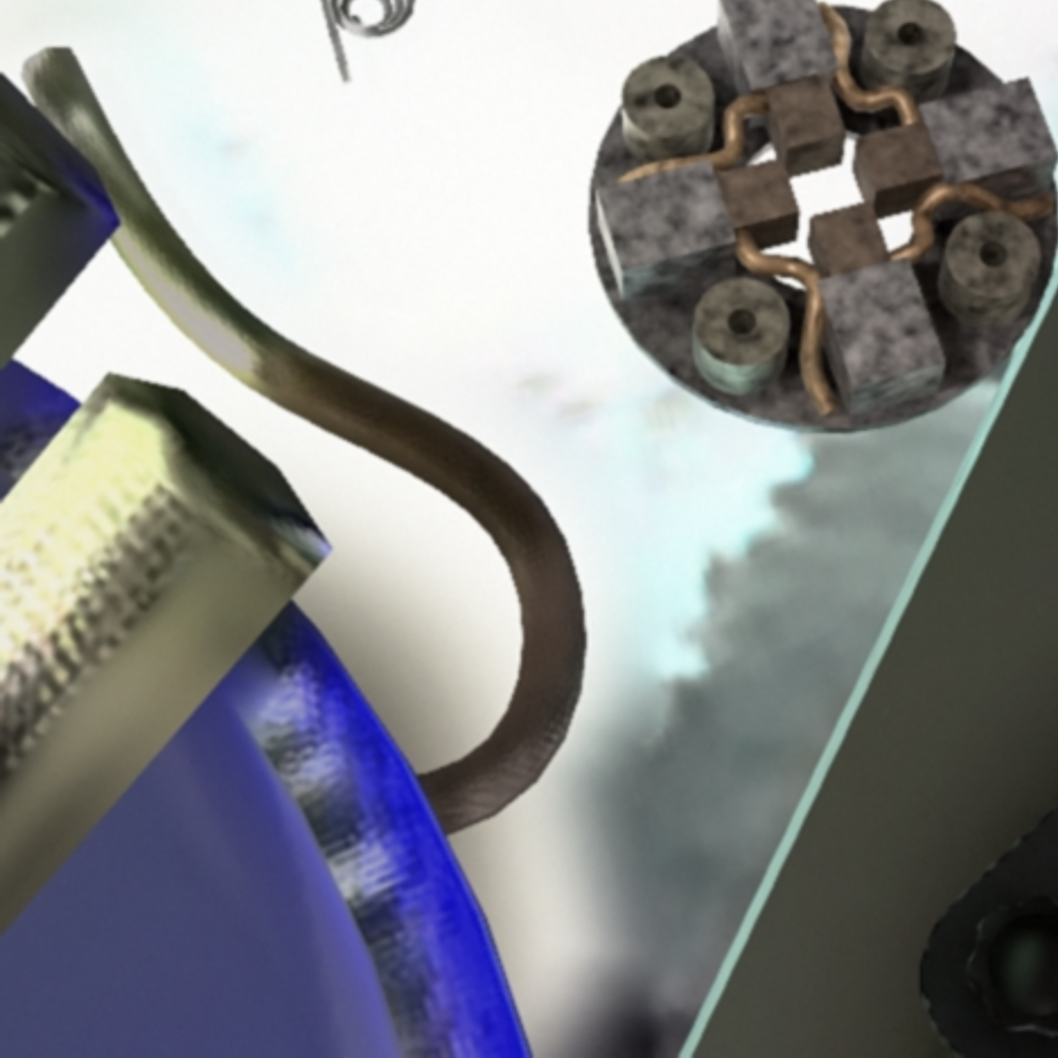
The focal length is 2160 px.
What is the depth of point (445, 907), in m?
0.167
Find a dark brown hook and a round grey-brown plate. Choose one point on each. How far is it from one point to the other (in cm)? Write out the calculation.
Dark brown hook: pixel (535, 535), depth ≈ 26.0 cm
Round grey-brown plate: pixel (756, 86), depth ≈ 27.8 cm
Offset in the image plane ≈ 6.4 cm
Depth offset = 27.8 - 26.0 = 1.8 cm
Straight-line distance = √(offset in the image plane² + depth offset²) = √(6.4² + 1.8²) = 6.6 cm
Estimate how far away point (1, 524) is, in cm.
15.9
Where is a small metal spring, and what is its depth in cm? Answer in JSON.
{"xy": [341, 7], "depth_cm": 29.1}
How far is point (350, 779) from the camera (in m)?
0.170
